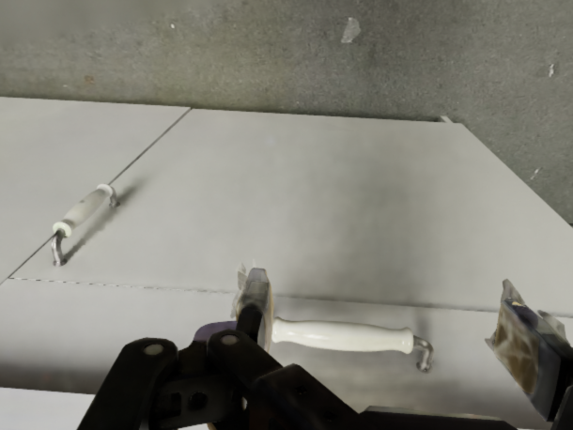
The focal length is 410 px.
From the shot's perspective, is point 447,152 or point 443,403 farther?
point 447,152

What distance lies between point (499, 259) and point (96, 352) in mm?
399

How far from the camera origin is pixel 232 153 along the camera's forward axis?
699 millimetres

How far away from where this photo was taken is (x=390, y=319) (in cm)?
35.4

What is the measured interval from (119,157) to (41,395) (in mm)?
469

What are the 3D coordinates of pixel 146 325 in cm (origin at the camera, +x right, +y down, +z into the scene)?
(-11.5, 9.0, 33.9)

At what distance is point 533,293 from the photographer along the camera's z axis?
39.5cm

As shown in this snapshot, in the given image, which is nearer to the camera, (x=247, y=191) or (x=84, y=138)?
(x=247, y=191)

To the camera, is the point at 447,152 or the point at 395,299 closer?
the point at 395,299

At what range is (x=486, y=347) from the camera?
1.080 ft

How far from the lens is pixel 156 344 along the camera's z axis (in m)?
0.108

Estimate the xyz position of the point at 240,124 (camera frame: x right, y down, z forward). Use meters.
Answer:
(-0.093, -0.186, 0.849)

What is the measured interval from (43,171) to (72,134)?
6.64 inches

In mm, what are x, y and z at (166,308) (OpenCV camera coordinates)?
(-103, 80, 358)

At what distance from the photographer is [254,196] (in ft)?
1.829

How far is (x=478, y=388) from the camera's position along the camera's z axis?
295 millimetres

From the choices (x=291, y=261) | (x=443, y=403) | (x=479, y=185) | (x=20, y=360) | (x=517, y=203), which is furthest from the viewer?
(x=479, y=185)

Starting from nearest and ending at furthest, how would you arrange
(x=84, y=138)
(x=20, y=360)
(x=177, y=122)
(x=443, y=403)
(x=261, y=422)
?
1. (x=261, y=422)
2. (x=443, y=403)
3. (x=20, y=360)
4. (x=84, y=138)
5. (x=177, y=122)

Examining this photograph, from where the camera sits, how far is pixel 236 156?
68.8 cm

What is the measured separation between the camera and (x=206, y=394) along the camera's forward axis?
0.349 feet

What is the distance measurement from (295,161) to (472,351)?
42.1cm

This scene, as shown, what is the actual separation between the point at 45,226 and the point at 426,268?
0.422 metres
